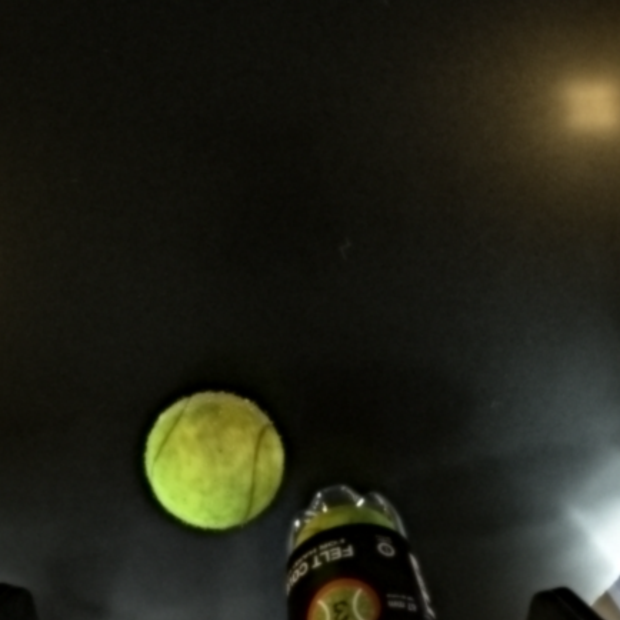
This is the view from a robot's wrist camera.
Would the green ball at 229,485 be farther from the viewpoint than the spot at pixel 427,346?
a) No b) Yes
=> a
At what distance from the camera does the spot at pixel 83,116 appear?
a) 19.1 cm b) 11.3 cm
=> a
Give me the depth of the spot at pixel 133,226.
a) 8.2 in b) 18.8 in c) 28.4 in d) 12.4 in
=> a
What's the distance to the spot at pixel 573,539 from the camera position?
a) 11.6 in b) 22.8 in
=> a
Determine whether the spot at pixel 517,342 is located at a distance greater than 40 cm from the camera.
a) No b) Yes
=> a
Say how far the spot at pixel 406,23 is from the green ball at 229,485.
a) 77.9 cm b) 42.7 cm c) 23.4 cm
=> c
